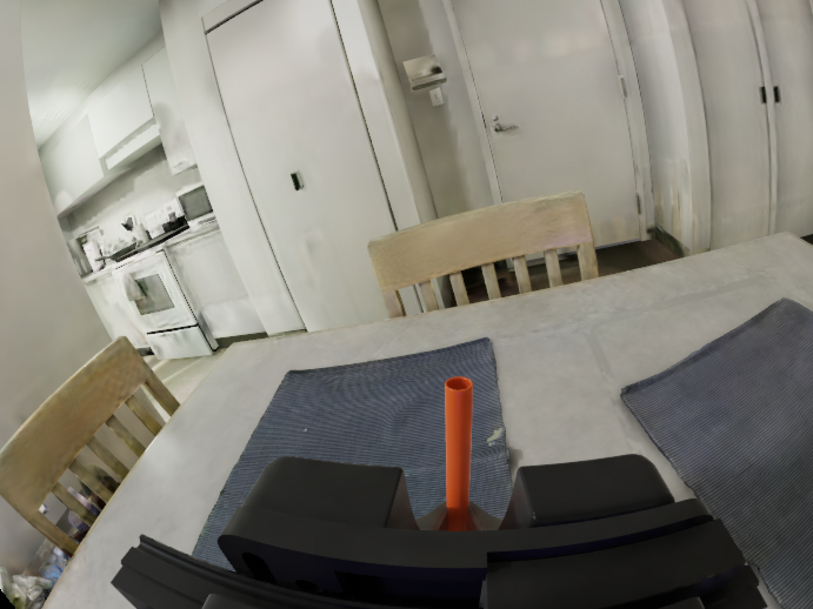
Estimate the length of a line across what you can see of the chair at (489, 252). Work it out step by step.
Physical size ≈ 41.0 cm
Edges: (375, 275), (591, 232)
Size in the image = √((591 − 375)² + (275 − 232)²) = 220 px
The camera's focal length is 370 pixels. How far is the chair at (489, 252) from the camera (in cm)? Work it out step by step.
Distance = focal length × physical size ÷ size in the image = 370 × 41.0 ÷ 220 = 69.0 cm
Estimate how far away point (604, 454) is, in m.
0.289
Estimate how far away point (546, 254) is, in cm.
67.4
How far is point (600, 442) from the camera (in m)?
0.303
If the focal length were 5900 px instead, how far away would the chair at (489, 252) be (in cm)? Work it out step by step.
Distance = focal length × physical size ÷ size in the image = 5900 × 41.0 ÷ 220 = 1099.5 cm
